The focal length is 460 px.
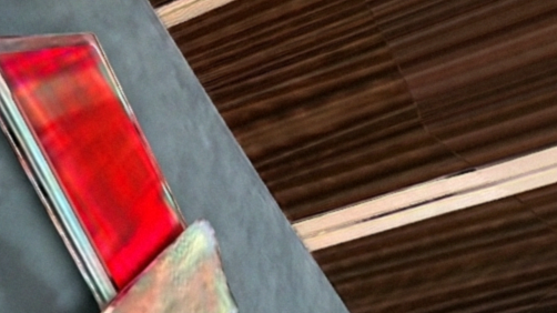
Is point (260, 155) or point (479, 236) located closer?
point (479, 236)

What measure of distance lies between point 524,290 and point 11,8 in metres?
0.76

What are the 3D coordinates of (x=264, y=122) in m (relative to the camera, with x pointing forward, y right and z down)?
(0.860, -0.025, -0.065)

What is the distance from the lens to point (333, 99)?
0.82 metres

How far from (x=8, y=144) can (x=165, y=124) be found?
130 mm

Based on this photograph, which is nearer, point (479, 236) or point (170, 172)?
point (170, 172)

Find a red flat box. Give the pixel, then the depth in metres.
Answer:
(39, 90), 0.203 metres

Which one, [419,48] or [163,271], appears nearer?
[163,271]

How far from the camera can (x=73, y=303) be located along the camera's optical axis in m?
0.21

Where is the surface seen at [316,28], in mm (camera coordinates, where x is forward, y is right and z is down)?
(842, 72, -241)

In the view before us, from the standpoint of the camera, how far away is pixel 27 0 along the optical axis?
0.23 meters

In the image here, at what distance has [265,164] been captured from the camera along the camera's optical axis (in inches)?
34.36

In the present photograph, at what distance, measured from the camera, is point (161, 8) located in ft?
2.98

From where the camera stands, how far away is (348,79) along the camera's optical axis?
80.8 centimetres

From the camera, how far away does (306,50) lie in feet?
2.75

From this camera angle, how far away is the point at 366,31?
803mm

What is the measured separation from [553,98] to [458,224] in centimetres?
26.0

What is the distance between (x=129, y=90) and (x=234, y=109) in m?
0.59
